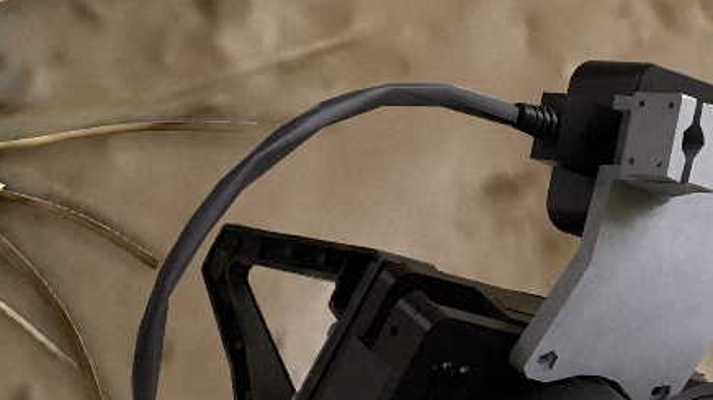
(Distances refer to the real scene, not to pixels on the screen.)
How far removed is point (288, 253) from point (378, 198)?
735 mm

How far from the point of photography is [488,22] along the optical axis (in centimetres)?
197.5

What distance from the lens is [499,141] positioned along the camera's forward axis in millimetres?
1963

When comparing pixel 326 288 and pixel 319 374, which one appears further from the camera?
pixel 326 288

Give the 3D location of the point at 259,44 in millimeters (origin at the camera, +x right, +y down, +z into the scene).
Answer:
(-38, -61, 1973)

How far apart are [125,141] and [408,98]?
83.2 centimetres

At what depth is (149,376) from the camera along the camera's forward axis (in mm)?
1094

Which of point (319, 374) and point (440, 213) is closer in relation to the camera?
point (319, 374)

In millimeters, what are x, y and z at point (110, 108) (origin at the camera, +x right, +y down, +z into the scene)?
(-96, -36, 1965)

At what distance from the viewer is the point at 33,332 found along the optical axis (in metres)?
1.93

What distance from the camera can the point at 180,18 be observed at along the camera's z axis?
1974mm

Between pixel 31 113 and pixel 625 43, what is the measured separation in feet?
0.77

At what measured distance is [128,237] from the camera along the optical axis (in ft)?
6.41

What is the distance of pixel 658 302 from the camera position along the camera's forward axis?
1.18 meters

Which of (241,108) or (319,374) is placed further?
(241,108)

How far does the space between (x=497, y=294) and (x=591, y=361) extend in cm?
3.0

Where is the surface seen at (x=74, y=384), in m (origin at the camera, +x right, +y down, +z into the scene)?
(-0.109, 0.071, 1.940)

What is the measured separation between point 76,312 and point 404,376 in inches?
31.36

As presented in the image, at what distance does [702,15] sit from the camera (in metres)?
1.97

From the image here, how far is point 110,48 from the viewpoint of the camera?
1.97 metres

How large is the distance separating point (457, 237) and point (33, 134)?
170 mm
